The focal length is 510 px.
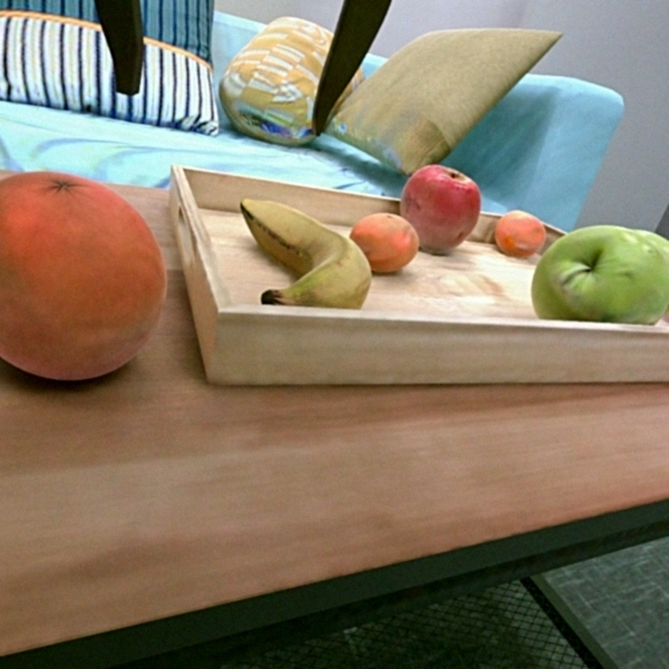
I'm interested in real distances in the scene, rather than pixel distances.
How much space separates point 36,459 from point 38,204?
83mm

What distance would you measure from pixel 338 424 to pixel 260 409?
0.033m

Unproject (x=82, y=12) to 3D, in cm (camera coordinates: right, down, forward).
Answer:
(-44.6, -57.0, 89.8)

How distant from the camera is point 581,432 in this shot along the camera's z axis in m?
0.249

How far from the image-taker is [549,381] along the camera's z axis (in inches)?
11.39

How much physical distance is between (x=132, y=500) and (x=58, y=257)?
0.266ft

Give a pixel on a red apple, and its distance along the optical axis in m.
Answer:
(451, 196), 0.455 m

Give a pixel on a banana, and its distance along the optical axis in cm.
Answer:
(288, 228), 35.1 cm

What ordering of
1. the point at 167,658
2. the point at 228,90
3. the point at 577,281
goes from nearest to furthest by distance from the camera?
the point at 167,658 < the point at 577,281 < the point at 228,90

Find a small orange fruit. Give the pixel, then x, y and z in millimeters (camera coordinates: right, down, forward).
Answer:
(388, 246), at (40, -65, 376)

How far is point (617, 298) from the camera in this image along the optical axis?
29.8 cm

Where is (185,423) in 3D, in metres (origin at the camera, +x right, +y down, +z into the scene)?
(-0.057, 0.034, 0.192)

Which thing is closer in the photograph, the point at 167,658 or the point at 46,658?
the point at 46,658

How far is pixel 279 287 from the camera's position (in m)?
0.326

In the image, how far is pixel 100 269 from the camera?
0.171 m

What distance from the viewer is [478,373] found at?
26.7 cm

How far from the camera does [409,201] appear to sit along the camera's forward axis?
0.472m

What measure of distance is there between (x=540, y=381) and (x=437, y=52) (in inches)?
32.64

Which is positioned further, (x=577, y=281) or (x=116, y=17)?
(x=577, y=281)

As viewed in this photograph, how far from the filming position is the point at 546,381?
0.289 metres
